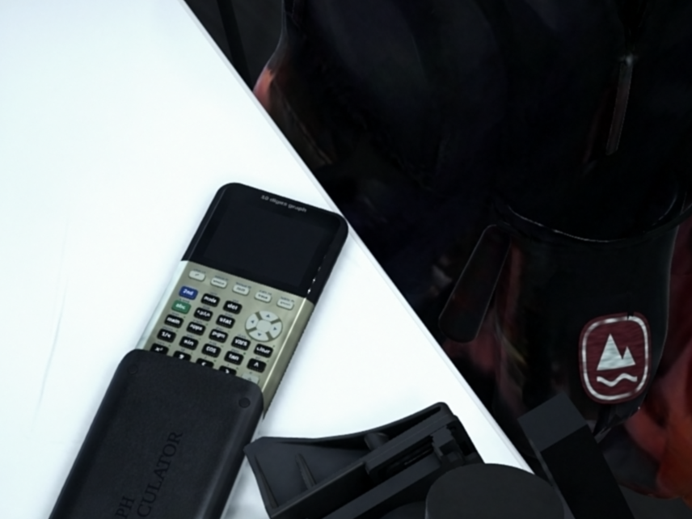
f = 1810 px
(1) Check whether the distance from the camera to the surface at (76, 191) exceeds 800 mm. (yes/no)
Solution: Yes
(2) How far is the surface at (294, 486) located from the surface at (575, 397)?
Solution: Roughly 360 mm
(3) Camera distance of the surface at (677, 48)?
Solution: Roughly 1057 mm
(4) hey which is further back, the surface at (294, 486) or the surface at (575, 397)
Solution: The surface at (575, 397)
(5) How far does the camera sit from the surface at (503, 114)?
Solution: Roughly 1080 mm
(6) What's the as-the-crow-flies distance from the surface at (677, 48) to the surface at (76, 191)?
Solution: Roughly 364 mm
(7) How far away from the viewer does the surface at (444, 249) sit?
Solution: Roughly 1164 mm
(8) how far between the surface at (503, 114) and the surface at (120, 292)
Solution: Roughly 250 mm
